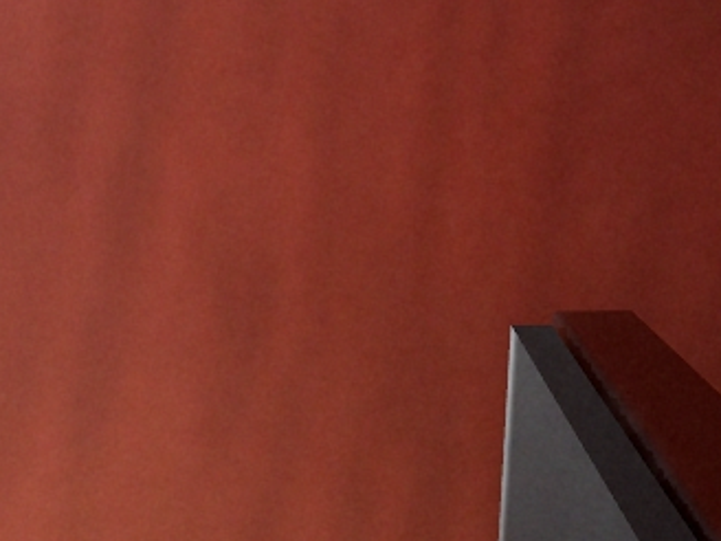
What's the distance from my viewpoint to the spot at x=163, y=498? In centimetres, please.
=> Its depth is about 12.3 cm.
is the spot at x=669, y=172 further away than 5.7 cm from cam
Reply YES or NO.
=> YES
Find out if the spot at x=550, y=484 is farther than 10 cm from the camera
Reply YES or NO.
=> NO
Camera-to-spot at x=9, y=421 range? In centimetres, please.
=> Close to 12.0 cm.
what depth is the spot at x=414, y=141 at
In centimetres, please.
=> I'd estimate 11.7 cm.
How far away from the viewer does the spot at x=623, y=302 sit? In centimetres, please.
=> 12.1 cm.
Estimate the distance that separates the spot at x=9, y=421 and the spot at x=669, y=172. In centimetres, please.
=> roughly 5.8 cm
